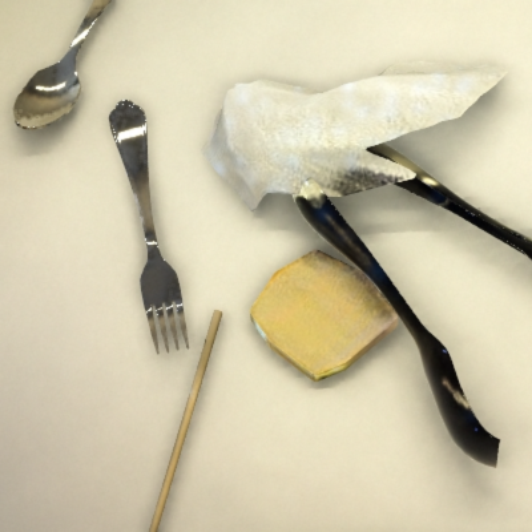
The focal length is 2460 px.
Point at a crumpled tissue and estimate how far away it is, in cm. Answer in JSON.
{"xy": [403, 100], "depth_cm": 147.6}
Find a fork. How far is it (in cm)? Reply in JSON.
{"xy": [161, 279], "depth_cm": 144.7}
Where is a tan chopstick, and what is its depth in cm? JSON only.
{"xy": [169, 475], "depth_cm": 139.3}
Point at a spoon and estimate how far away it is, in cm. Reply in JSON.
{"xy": [33, 111], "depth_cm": 149.5}
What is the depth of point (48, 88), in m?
1.509
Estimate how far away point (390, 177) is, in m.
1.453
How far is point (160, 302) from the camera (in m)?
1.445
